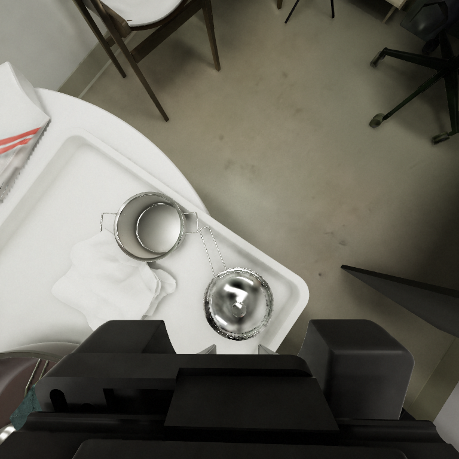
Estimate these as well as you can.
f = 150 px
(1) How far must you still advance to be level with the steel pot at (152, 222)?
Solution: 13.5 centimetres
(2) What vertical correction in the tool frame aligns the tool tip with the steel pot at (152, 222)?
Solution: up by 9.0 centimetres
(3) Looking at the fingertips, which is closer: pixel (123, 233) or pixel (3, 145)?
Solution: pixel (123, 233)
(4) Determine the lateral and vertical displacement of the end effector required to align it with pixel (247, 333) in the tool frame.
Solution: right by 1.6 centimetres; down by 5.5 centimetres
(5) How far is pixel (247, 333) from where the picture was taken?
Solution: 21.0 centimetres
